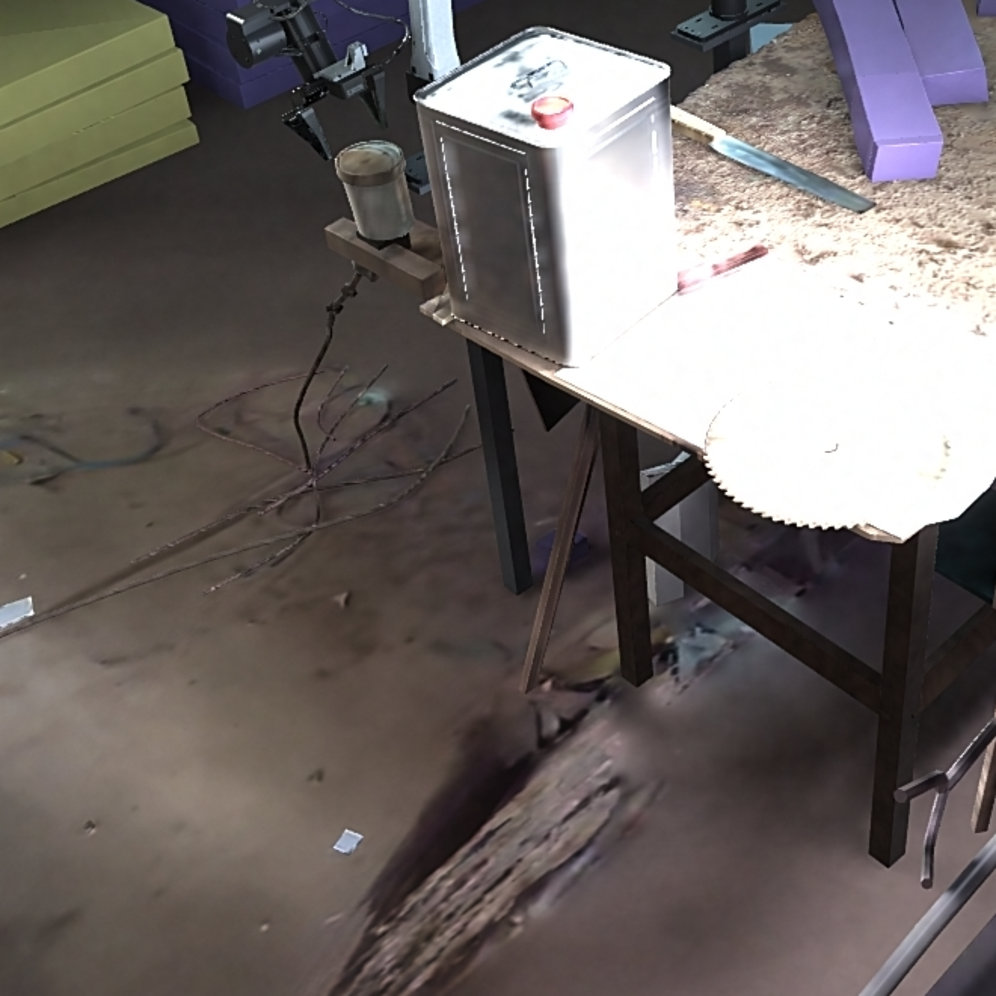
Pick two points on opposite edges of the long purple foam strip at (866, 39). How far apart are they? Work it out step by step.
Actual size ≈ 12.4 cm
Opposite edges: (831, 52), (902, 28)
Size in the image = √((902 - 831)² + (52 - 28)²) = 75 px
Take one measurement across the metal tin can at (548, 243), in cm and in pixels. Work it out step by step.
Actual size ≈ 44.1 cm
Opposite edges: (539, 25), (553, 363)
Size in the image = √((553 - 539)² + (363 - 25)²) = 338 px
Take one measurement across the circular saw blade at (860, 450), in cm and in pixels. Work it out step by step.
Actual size ≈ 29.8 cm
Opposite edges: (703, 450), (950, 450)
Size in the image = 950 - 703 = 247 px
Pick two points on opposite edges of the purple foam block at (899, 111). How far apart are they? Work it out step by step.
Actual size ≈ 12.4 cm
Opposite edges: (852, 129), (928, 101)
Size in the image = √((928 - 852)² + (129 - 101)²) = 81 px
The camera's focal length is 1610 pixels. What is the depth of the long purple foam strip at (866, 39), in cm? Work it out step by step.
Distance from the camera = focal length × actual size / size in the image = 1610 × 12.4 / 75 = 266.2 cm
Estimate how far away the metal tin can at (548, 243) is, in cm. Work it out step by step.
Distance from the camera = focal length × actual size / size in the image = 1610 × 44.1 / 338 = 210.1 cm
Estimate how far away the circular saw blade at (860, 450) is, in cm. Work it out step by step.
Distance from the camera = focal length × actual size / size in the image = 1610 × 29.8 / 247 = 194.2 cm
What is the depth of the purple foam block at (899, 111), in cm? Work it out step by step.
Distance from the camera = focal length × actual size / size in the image = 1610 × 12.4 / 81 = 246.5 cm
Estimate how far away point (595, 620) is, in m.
3.14
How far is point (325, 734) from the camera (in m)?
3.00
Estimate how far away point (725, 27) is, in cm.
280.4
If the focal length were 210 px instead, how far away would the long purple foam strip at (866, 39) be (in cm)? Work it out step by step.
Distance from the camera = focal length × actual size / size in the image = 210 × 12.4 / 75 = 34.7 cm
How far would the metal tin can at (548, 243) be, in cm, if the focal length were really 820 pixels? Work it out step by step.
Distance from the camera = focal length × actual size / size in the image = 820 × 44.1 / 338 = 107.0 cm
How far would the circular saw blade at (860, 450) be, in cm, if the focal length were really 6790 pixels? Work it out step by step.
Distance from the camera = focal length × actual size / size in the image = 6790 × 29.8 / 247 = 819.2 cm
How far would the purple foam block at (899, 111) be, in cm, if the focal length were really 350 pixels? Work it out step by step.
Distance from the camera = focal length × actual size / size in the image = 350 × 12.4 / 81 = 53.6 cm
